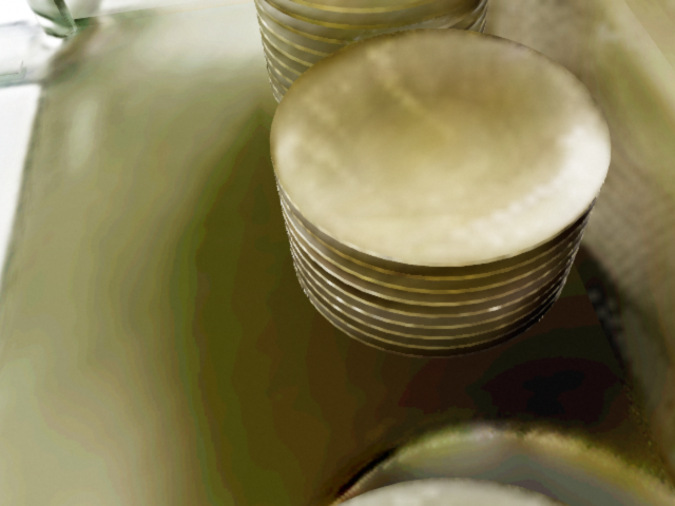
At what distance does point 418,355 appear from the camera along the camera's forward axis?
27.9 centimetres

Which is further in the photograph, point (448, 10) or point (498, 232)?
point (448, 10)

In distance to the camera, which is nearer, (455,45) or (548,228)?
(548,228)

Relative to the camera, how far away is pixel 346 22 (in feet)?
1.013

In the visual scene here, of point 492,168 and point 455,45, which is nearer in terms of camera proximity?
point 492,168

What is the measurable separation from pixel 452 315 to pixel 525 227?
1.79 inches

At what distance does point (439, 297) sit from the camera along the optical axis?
0.245 meters

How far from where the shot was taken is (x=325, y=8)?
11.97 inches

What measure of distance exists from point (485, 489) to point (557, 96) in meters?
0.165

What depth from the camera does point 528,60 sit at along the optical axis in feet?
0.942

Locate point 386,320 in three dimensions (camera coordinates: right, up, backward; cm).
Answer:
(2.0, -2.8, -26.2)

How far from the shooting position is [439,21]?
320 millimetres

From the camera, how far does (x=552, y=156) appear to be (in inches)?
10.19

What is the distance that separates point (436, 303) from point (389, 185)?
0.175 feet

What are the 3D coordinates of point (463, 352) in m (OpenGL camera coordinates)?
(0.055, -0.044, -0.278)

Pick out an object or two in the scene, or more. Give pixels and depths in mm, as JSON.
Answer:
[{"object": "small plate", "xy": [352, 162], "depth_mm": 272}]

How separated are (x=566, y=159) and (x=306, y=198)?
0.105m

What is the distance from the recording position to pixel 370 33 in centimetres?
31.9
